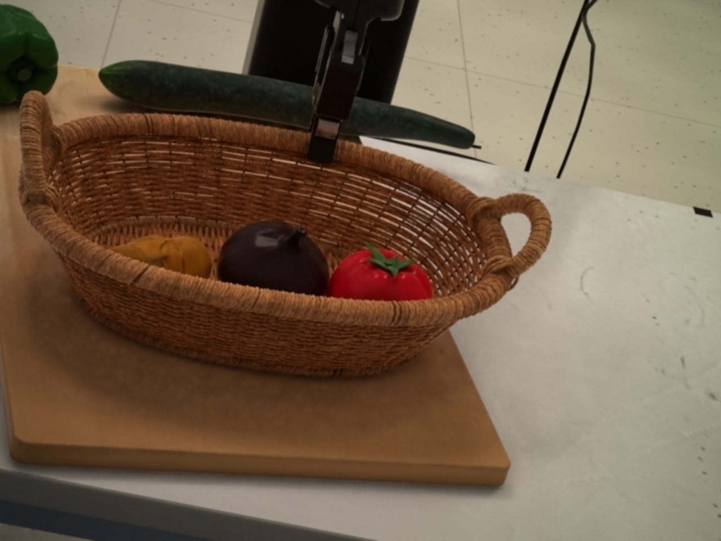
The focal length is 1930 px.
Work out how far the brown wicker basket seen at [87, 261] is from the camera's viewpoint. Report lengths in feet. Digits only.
4.4
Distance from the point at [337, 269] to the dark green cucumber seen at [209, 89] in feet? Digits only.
1.1
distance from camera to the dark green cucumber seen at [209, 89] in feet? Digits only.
5.7
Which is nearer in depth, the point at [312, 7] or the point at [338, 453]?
point at [338, 453]
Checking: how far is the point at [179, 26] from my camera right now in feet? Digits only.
10.5
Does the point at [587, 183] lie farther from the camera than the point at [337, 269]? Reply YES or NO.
YES
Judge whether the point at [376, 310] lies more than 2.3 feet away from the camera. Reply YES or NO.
YES
